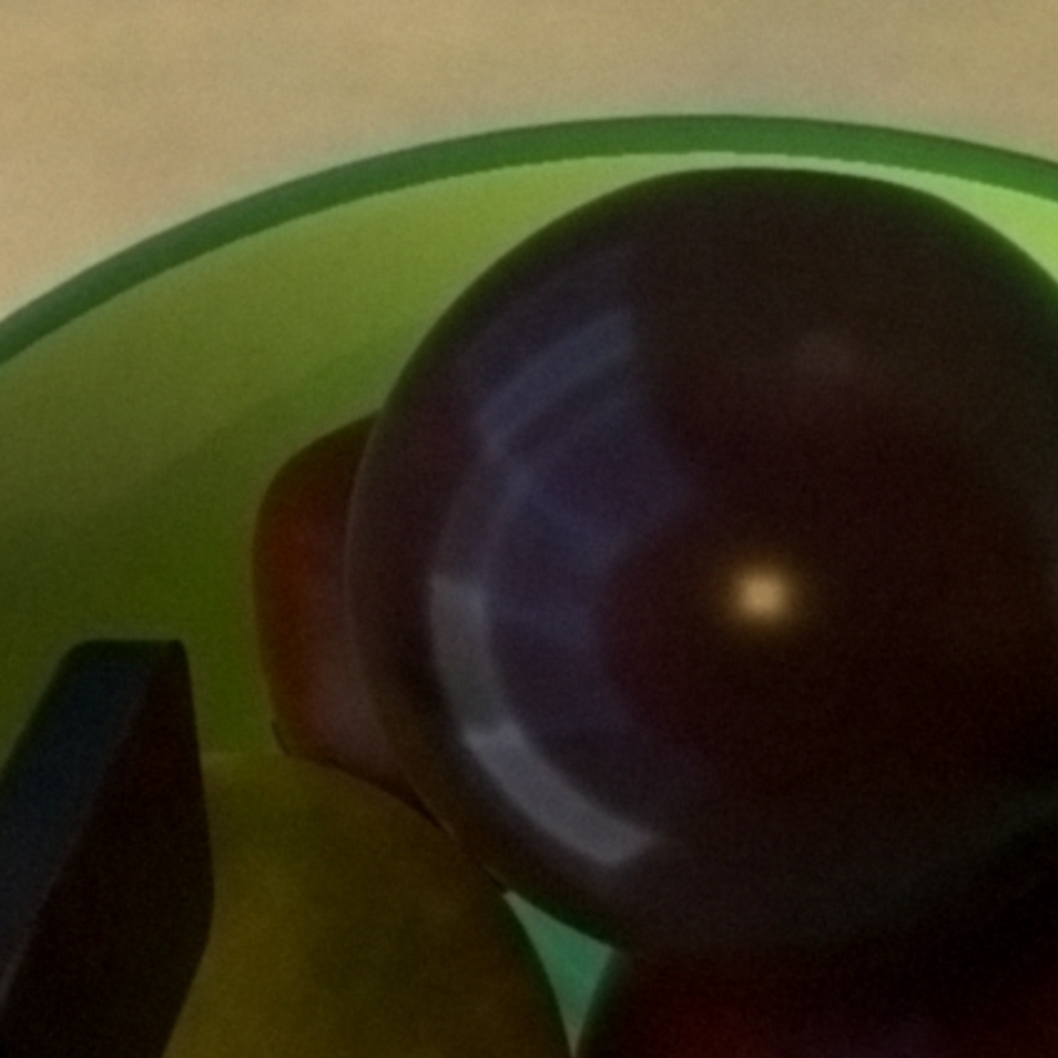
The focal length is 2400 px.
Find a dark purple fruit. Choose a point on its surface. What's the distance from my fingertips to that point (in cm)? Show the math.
Where the fingertips would meet: pixel (717, 715), depth ≈ 15.6 cm
Dark purple fruit: pixel (902, 568), depth ≈ 13.9 cm
Ahead = object depth − fingertip depth = 13.9 − 15.6 = -1.7 cm
Right of the fingertips ≈ 1.1 cm
Down from the fingertips ≈ -1.1 cm
Total distance = √(ahead² + right² + down²) = √((-1.7)² + 1.1² + (-1.1)²) = 2.3 cm
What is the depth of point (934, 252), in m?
0.149
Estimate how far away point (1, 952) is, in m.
0.116
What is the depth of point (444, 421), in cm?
14.6
